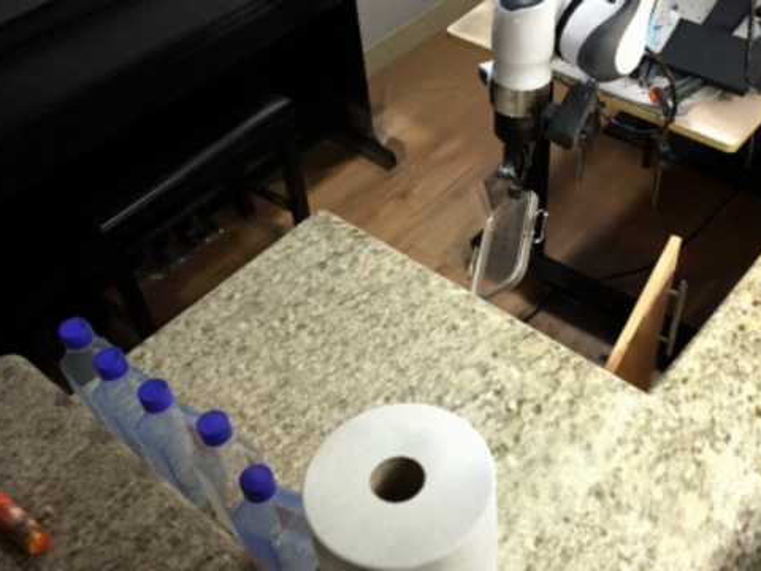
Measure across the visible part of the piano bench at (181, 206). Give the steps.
Real span ≈ 64.5 cm
Opposite edges: (68, 274), (296, 139)
Span in pixels = sqrt((296 - 68)^2 + (274 - 139)^2) = 265 px
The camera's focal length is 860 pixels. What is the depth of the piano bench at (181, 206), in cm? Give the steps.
Distance from the camera = focal length * real span / span in pixels = 860 * 64.5 / 265 = 209.3 cm
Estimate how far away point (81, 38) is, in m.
1.819
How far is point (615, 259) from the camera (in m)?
2.417
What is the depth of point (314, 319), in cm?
114.5
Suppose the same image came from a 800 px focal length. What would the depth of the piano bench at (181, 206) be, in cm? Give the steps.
Distance from the camera = focal length * real span / span in pixels = 800 * 64.5 / 265 = 194.7 cm
